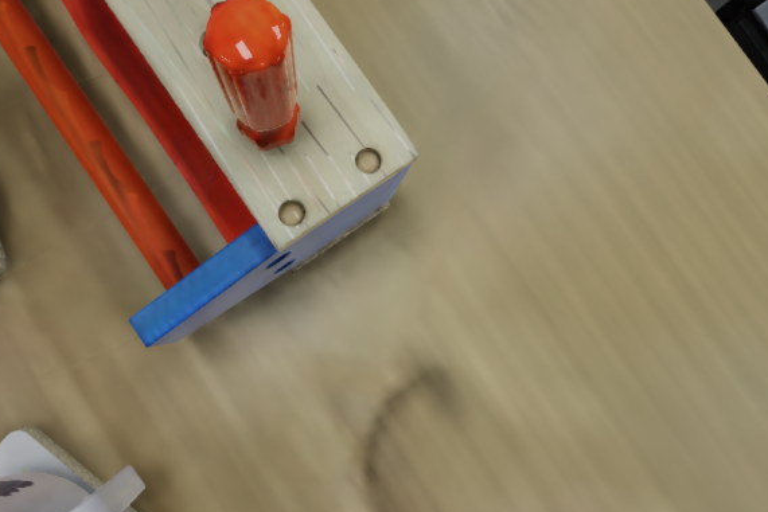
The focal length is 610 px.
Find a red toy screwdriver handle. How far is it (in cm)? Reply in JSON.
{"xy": [261, 63], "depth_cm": 16.8}
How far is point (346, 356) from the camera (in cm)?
35.0
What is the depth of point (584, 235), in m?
0.375
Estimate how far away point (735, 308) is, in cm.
37.7
